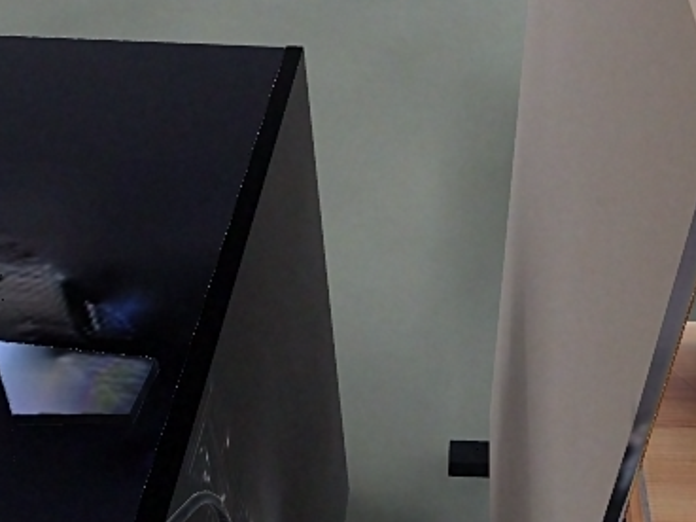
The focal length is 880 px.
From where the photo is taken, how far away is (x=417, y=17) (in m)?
1.696

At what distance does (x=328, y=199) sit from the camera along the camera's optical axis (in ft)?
4.315

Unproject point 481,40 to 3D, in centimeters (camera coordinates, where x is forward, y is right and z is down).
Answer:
(162.7, 25.1, -41.0)

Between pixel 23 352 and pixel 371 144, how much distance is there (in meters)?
1.050

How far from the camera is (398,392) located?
1.050 meters

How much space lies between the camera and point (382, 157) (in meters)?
1.382

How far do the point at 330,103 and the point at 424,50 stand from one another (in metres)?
0.236

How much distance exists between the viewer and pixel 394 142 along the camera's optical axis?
140.9 centimetres

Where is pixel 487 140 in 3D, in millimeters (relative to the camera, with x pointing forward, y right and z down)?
(1402, 226, -193)

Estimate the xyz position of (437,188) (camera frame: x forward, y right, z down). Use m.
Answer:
(1.322, 0.138, -0.109)

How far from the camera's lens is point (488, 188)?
1.316 m

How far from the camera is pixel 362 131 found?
4.708ft

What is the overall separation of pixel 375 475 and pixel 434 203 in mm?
469

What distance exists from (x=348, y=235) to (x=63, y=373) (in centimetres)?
88.0

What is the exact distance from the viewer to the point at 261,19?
170.9 centimetres

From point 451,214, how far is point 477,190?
2.77 inches

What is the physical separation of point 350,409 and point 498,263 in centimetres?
30.9

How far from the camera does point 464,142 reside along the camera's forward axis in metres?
1.401
